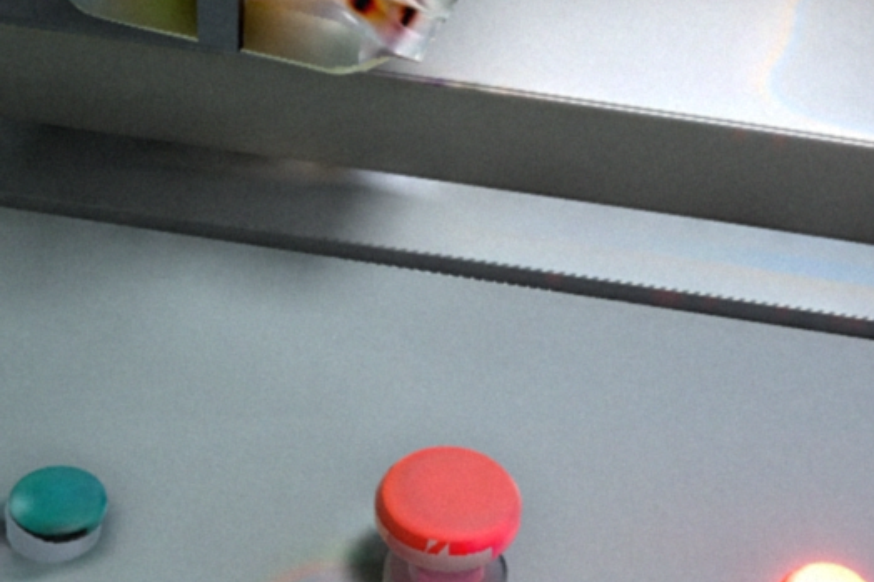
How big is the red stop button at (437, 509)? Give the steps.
Real size: about 3.8 cm
Endpoints: (373, 509), (522, 509)
Size in pixels = 522 - 373 = 149 px
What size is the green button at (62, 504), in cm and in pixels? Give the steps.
Real size: about 2.5 cm
Endpoints: (8, 504), (106, 504)
Size in pixels = 106 - 8 = 98 px
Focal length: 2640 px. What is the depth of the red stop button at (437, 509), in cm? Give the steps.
Distance = focal length * real size / size in pixels = 2640 * 3.8 / 149 = 67.3 cm
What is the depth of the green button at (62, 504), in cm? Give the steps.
Distance = focal length * real size / size in pixels = 2640 * 2.5 / 98 = 67.3 cm
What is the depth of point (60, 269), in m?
0.773
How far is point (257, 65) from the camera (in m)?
0.796
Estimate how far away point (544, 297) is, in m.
0.785
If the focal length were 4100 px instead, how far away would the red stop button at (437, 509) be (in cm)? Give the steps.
Distance = focal length * real size / size in pixels = 4100 * 3.8 / 149 = 104.6 cm
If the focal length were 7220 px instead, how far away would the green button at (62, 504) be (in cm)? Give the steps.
Distance = focal length * real size / size in pixels = 7220 * 2.5 / 98 = 184.2 cm
